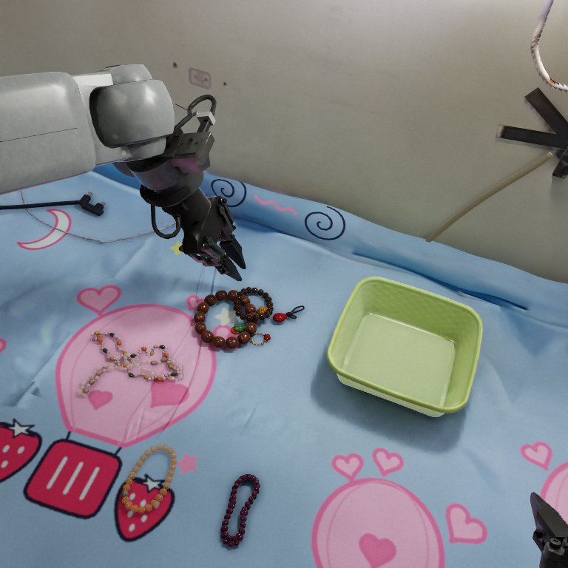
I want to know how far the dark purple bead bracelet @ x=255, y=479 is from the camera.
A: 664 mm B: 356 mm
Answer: A: 664 mm
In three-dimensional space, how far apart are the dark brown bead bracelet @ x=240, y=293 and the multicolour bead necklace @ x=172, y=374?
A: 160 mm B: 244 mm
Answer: A: 160 mm
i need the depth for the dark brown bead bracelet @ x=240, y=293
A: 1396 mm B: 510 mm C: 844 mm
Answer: C: 844 mm
